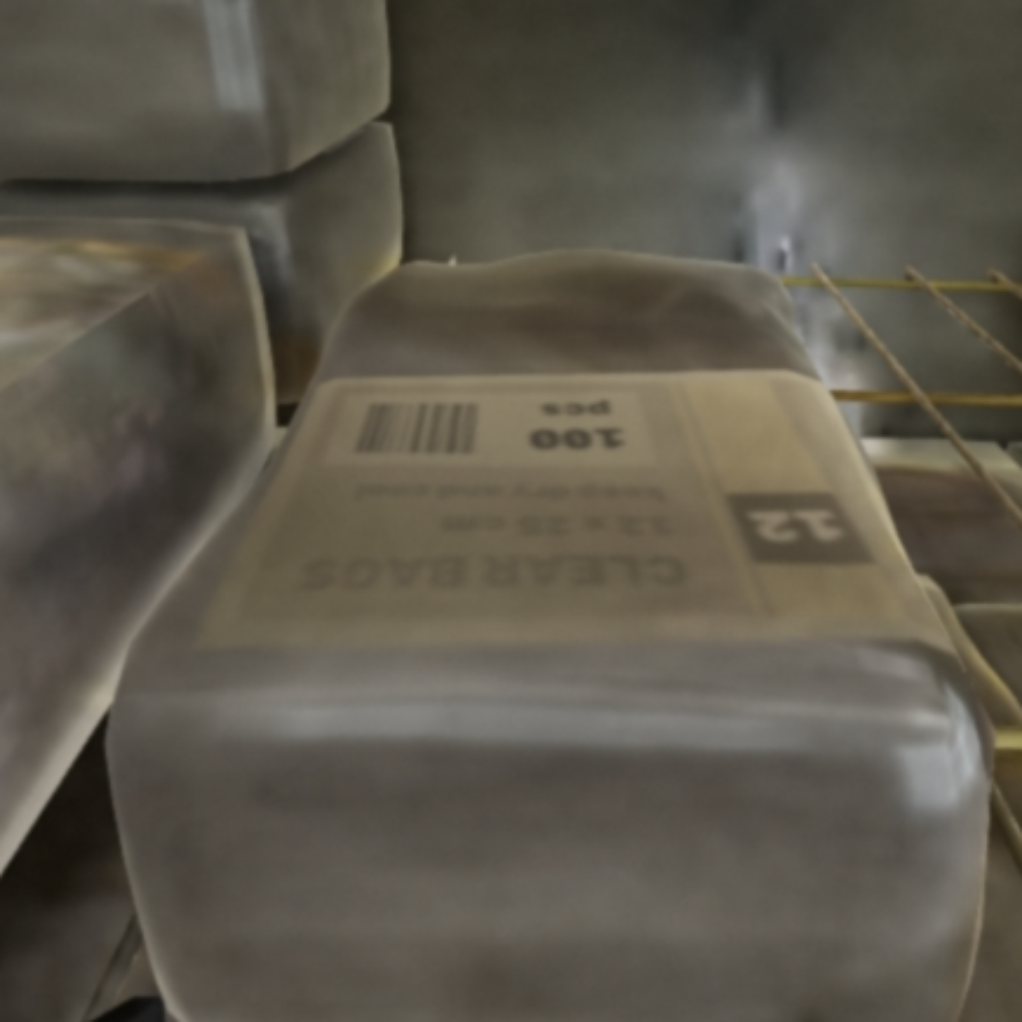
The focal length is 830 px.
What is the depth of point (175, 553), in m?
0.186
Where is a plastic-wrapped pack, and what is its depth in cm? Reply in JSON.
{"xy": [536, 499], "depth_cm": 11.8}
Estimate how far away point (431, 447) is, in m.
0.129
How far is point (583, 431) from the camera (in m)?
0.136
